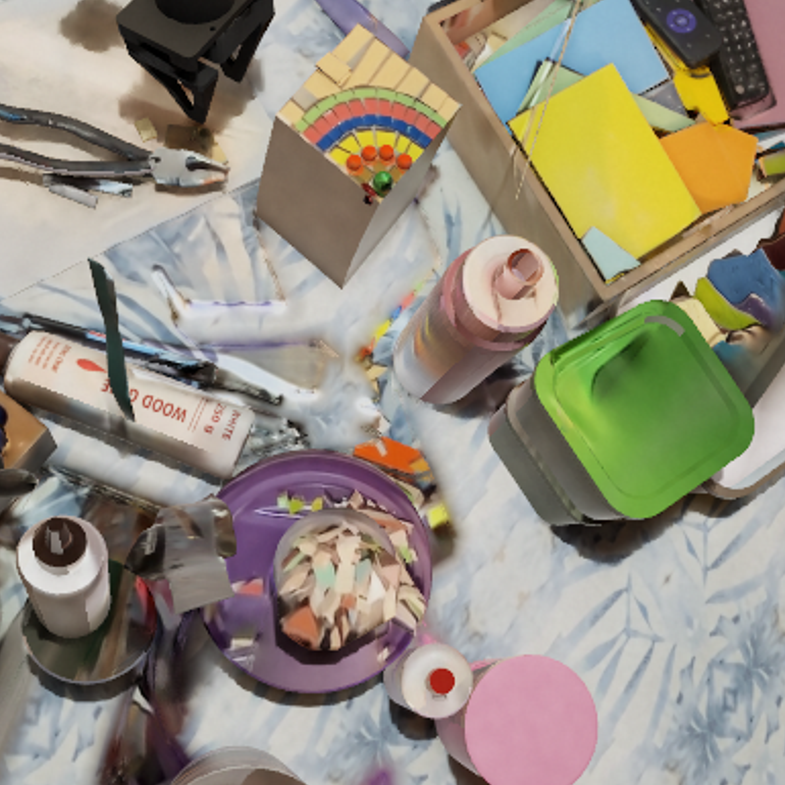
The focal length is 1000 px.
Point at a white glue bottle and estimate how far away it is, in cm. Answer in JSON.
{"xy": [213, 433], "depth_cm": 76.7}
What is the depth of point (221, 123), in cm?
87.4
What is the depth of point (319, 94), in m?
0.73
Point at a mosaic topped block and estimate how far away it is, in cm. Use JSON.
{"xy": [323, 196], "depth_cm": 76.4}
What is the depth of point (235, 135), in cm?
87.5
